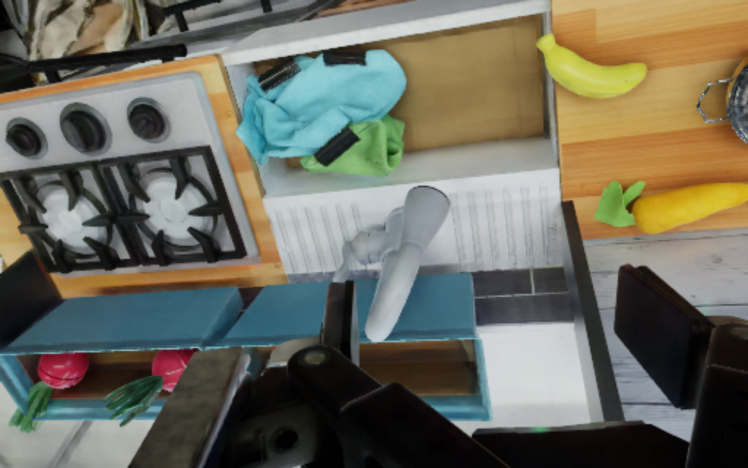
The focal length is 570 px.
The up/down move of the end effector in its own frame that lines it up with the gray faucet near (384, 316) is 13.0cm down.
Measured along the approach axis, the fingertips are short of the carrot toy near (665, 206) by 35.1cm.
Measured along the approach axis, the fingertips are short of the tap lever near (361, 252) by 39.0cm.
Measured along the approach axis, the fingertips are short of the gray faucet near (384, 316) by 22.1cm.
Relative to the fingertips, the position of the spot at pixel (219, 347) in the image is lower.
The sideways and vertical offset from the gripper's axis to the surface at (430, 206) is 1.6cm right and 6.1cm down.
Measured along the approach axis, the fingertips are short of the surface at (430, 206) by 27.4cm.
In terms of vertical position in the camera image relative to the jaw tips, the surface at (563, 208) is further up.
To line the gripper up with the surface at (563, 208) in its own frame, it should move 16.3cm right and 10.0cm down.
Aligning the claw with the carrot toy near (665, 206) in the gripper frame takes 24.5cm right and 8.7cm down.
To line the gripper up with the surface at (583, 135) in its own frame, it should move 17.4cm right and 2.6cm down.
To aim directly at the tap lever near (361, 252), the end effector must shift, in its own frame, down.
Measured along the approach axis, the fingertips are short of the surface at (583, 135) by 38.9cm.
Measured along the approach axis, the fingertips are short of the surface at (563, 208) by 38.9cm.
